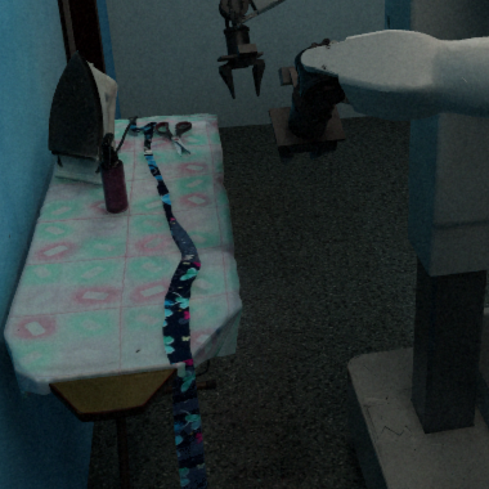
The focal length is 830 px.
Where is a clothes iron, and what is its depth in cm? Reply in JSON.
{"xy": [77, 92], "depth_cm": 169.1}
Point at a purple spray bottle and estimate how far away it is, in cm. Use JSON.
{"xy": [119, 198], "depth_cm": 161.2}
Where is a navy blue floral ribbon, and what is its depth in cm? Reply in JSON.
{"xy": [182, 413], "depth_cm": 127.3}
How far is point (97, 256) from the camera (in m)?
1.486
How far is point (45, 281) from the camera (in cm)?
141.6
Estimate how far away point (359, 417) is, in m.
2.019
